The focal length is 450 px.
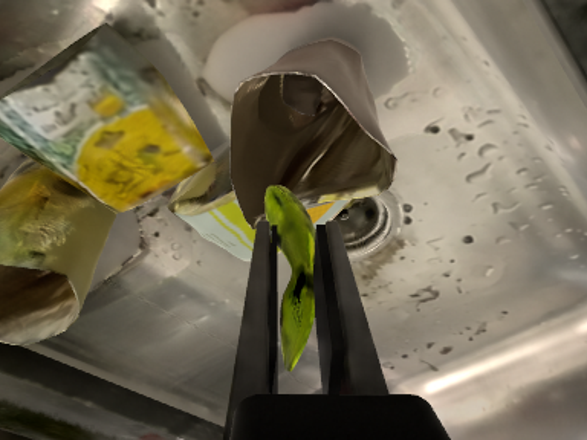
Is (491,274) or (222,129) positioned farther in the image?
(491,274)

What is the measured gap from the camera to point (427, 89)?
0.282m

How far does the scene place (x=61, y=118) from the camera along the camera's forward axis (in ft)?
0.813

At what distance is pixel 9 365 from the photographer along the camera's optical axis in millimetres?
274

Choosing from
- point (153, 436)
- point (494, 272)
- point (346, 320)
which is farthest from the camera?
point (494, 272)

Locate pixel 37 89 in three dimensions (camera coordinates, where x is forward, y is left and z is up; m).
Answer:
(0.236, 0.139, 0.071)

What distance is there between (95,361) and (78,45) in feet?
0.705

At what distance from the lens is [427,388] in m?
0.520

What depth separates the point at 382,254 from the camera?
39.3 centimetres

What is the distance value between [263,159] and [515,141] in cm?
17.1

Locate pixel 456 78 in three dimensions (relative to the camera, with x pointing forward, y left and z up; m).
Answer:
(0.274, -0.098, 0.086)

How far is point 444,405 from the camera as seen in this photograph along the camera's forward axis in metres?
0.507

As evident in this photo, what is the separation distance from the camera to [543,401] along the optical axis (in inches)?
17.55

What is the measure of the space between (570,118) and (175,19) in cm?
21.0

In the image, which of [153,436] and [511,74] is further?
[153,436]

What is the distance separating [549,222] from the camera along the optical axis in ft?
1.182

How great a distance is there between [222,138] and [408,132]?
0.127m
